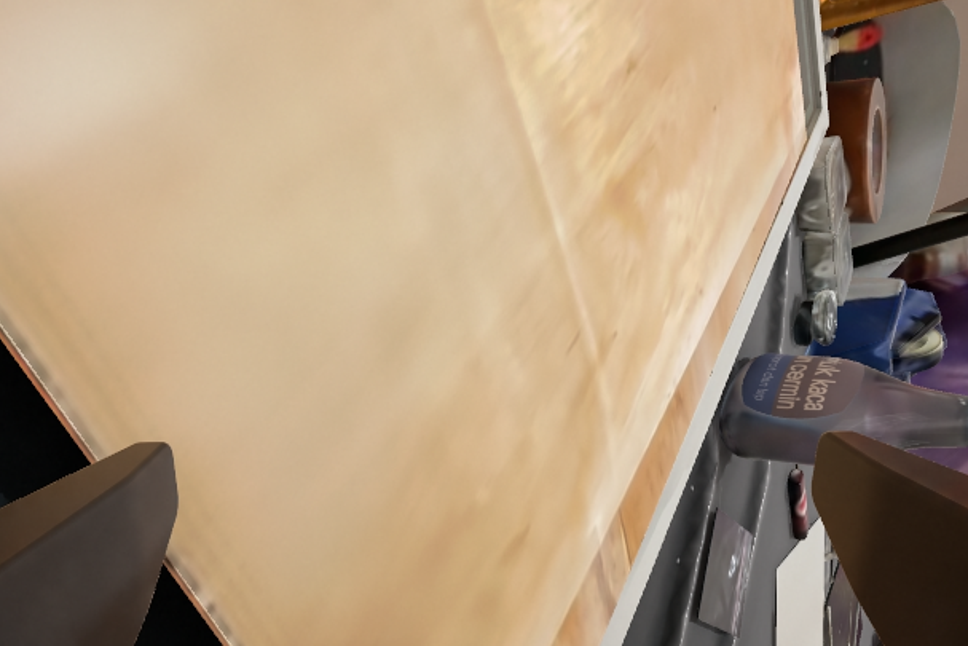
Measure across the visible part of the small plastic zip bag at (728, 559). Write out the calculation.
True span ≈ 6.9 cm
Endpoints: (717, 628), (735, 521)
Span in pixels = √((735 − 717)² + (628 − 521)²) = 109 px
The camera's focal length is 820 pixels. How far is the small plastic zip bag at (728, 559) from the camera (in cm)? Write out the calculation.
Depth = focal length × true span ÷ span in pixels = 820 × 6.9 ÷ 109 = 51.9 cm
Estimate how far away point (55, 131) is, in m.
0.134
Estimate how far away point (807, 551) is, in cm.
78.3
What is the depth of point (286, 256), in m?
0.178
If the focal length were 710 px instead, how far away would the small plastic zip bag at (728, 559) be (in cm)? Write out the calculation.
Depth = focal length × true span ÷ span in pixels = 710 × 6.9 ÷ 109 = 44.9 cm
